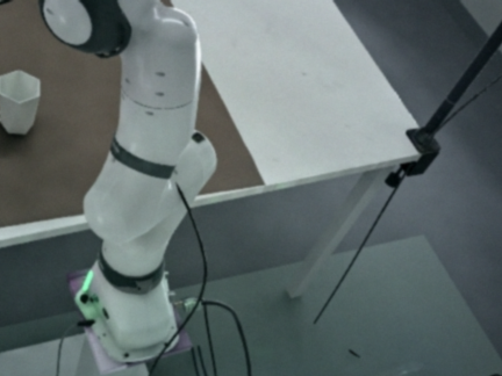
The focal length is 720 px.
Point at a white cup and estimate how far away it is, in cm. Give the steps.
Location: (13, 94)
Edges: (9, 73), (9, 133)
Apparent size = 133 − 73 = 60 px
Actual size ≈ 11.7 cm
Depth = focal length × actual size ÷ apparent size = 720 × 11.7 ÷ 60 = 140.4 cm
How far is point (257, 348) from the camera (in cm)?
214.9
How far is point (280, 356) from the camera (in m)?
2.152
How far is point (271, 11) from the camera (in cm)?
186.6
